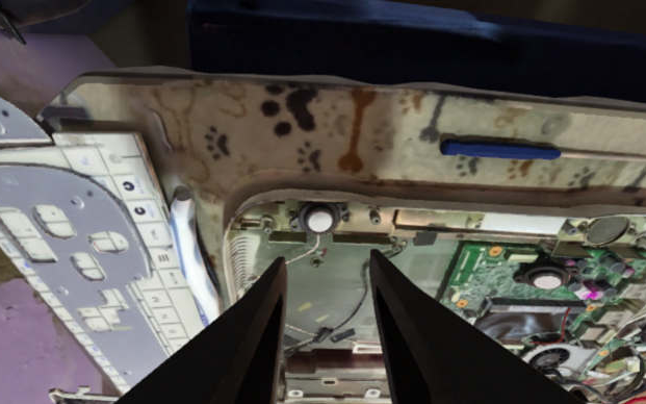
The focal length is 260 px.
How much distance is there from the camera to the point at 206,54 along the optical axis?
0.17 meters

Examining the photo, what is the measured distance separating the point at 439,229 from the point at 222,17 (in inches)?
7.24

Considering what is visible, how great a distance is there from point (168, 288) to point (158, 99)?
116mm

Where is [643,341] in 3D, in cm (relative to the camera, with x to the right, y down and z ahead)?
(26.6, 11.5, 21.5)

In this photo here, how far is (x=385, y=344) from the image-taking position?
9.1 cm

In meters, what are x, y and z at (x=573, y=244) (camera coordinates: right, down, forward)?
(0.151, 0.025, 0.155)

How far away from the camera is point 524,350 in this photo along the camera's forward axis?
19.7 centimetres

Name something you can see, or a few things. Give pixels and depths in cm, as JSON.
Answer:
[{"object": "grey plate", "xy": [88, 208], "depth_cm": 13.5}, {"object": "screwdriver", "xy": [485, 147], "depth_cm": 12.4}, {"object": "round black speaker", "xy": [541, 279], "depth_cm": 15.2}]

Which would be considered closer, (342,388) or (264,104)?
(264,104)

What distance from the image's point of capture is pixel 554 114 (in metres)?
0.12

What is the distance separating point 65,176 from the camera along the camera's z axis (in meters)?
0.12

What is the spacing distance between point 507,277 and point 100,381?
555 millimetres

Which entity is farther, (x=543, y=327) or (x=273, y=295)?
(x=543, y=327)

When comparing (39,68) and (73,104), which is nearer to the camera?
(73,104)

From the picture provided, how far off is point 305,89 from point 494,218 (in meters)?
0.12

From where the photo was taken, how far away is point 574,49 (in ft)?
0.57

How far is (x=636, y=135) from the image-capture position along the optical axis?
12.9 centimetres

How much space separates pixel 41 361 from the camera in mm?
361
